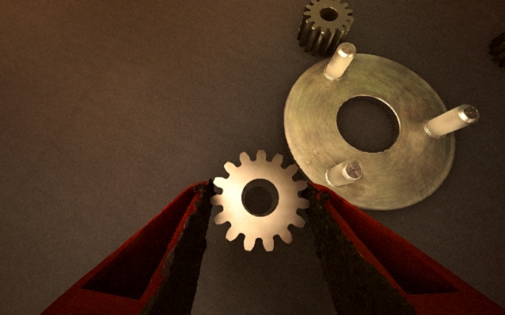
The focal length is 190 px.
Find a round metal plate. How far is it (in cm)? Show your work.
Pixel: (323, 83)
Endpoints: (292, 88), (448, 174)
Span in pixels = √((448 − 292)² + (174 − 88)²) = 178 px
Physical span ≈ 13.7 cm
Depth = focal length × physical span ÷ span in pixels = 190 × 13.7 ÷ 178 = 14.6 cm
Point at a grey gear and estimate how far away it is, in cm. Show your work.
Pixel: (275, 216)
Endpoints: (259, 149), (259, 237)
Span in pixels = 237 − 149 = 88 px
Physical span ≈ 3.6 cm
Depth = focal length × physical span ÷ span in pixels = 190 × 3.6 ÷ 88 = 7.8 cm
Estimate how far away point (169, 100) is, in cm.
16.6
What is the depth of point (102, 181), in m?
0.148
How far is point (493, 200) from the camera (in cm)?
14.4
